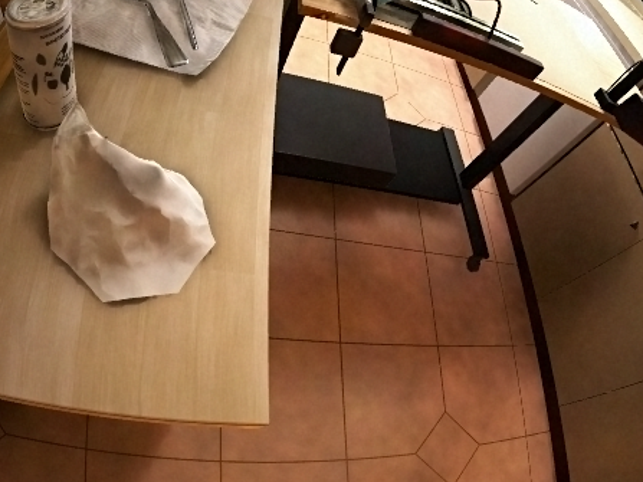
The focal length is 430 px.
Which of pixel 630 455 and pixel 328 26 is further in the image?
pixel 328 26

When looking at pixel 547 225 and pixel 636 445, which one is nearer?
pixel 636 445

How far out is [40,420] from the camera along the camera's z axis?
2.976 feet

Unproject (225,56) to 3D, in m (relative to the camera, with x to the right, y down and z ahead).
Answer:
(-0.103, -0.190, 0.417)

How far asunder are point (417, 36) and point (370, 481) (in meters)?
1.152

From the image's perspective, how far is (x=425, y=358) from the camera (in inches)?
54.53

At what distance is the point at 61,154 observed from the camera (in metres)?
0.263

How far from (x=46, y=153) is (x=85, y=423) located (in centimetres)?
93.5

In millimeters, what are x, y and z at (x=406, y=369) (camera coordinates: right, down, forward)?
(271, 416, 1345)

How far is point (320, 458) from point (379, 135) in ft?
3.590

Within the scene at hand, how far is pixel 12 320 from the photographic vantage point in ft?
0.795

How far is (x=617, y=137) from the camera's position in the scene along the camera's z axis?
1.251 meters

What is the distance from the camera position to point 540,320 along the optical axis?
1573 mm

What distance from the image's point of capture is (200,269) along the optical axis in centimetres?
31.0

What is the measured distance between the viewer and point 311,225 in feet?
4.827

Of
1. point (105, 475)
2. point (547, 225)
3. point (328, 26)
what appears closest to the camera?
point (105, 475)

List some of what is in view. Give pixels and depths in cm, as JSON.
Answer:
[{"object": "crumpled tissue", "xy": [91, 216], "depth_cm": 26.6}, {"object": "white shaker canister", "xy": [40, 35], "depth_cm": 23.1}, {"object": "white napkin", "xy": [94, 0], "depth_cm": 39.1}]

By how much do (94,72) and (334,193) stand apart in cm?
124.3
